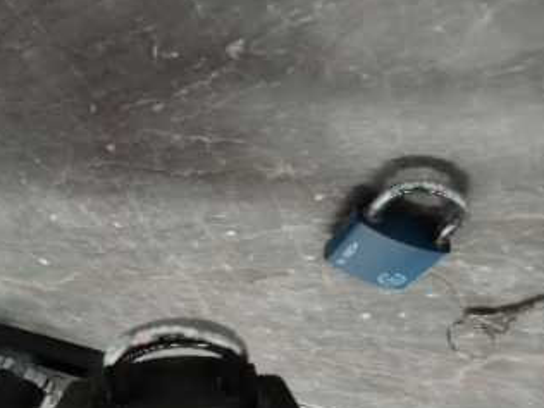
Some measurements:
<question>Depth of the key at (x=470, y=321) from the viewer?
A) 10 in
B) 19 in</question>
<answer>A</answer>
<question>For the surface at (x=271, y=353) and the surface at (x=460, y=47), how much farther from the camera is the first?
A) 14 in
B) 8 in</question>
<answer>B</answer>
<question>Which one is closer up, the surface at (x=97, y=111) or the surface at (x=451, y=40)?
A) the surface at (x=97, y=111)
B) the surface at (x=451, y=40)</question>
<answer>B</answer>
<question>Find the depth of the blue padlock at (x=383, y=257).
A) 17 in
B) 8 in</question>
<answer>B</answer>
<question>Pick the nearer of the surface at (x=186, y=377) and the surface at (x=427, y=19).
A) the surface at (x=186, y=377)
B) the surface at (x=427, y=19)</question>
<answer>A</answer>
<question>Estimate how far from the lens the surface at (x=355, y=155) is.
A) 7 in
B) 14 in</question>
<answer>A</answer>
